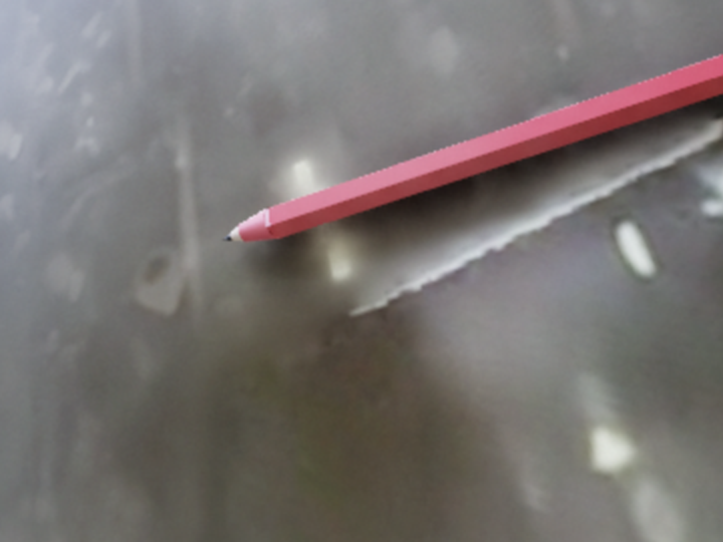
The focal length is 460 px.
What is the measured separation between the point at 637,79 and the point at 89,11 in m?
0.137

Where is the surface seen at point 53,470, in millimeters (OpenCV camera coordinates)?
(-59, 39, 108)

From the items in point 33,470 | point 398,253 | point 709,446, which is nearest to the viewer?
point 709,446

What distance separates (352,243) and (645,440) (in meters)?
0.060

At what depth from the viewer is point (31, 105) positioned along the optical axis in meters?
0.132

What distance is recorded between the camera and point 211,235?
0.104 meters

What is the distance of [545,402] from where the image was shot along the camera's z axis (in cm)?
7.4

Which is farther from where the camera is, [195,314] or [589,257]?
[195,314]

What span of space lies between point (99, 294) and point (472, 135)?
8.7 cm

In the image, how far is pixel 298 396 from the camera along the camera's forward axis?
9.1cm

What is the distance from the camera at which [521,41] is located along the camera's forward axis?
0.085m

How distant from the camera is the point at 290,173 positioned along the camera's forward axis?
100 millimetres

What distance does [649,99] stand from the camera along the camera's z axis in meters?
0.068

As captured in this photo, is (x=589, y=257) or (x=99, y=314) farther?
(x=99, y=314)

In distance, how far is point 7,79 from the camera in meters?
0.137

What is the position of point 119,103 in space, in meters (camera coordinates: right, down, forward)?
(-0.056, -0.041, 0.121)

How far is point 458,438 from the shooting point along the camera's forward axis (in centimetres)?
7.8

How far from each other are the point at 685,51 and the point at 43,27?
0.158m

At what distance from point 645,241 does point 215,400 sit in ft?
0.276

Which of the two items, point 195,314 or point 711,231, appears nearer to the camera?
point 711,231

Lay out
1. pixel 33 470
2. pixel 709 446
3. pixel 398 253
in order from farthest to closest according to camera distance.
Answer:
pixel 33 470 → pixel 398 253 → pixel 709 446

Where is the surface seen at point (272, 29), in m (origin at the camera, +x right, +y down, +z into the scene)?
(-0.019, -0.056, 0.108)

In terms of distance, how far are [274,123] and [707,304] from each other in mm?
91
